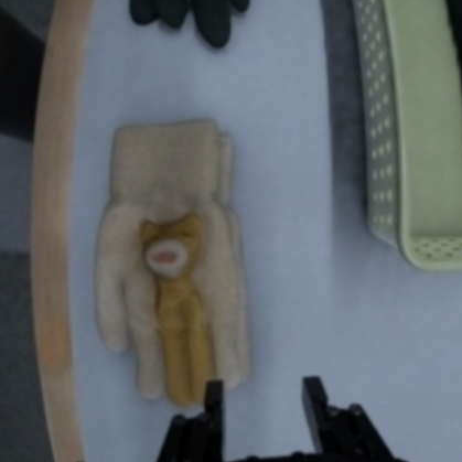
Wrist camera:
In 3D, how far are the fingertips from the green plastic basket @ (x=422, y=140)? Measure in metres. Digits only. 0.212
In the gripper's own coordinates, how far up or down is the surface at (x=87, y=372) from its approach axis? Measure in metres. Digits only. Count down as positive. 0.066
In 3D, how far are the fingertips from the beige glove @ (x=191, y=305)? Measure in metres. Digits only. 0.076
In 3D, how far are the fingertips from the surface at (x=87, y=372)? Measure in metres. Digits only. 0.176
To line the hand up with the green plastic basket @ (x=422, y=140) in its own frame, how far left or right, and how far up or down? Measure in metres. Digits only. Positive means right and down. 0.131, -0.119
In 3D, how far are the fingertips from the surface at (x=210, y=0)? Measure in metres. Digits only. 0.266
